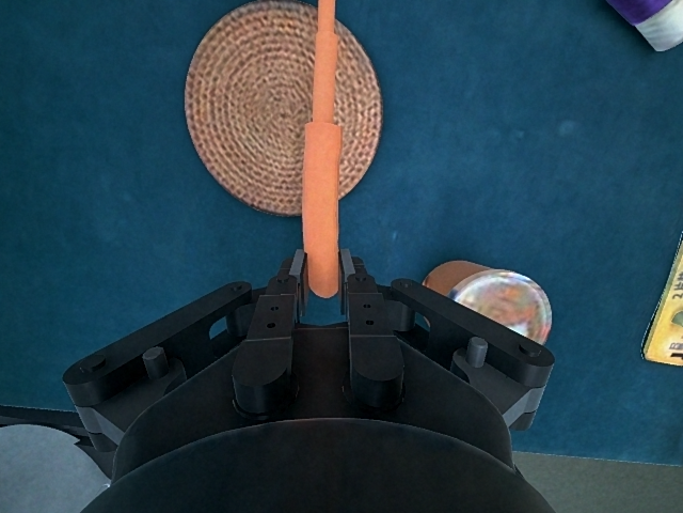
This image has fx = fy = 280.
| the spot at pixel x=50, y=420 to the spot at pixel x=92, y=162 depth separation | 6 centimetres |
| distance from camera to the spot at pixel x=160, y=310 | 26 centimetres |
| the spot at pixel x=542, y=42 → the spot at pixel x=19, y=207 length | 47 centimetres |
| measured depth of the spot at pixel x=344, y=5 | 22 centimetres |
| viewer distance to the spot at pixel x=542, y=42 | 23 centimetres |
